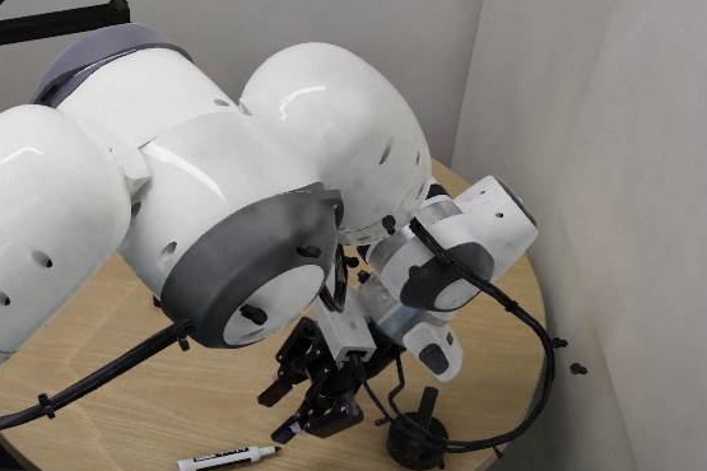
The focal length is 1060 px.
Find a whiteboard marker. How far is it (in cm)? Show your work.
Position in the image: (222, 462)
Edge pixels: (177, 469), (281, 447)
Apparent span = sqrt((281 - 177)^2 + (469 - 447)^2) = 106 px
True span ≈ 12.2 cm
Distance from the camera = focal length * true span / apparent span = 1060 * 12.2 / 106 = 122.0 cm
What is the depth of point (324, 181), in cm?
63.1
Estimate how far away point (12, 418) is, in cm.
55.7
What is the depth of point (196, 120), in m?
0.589
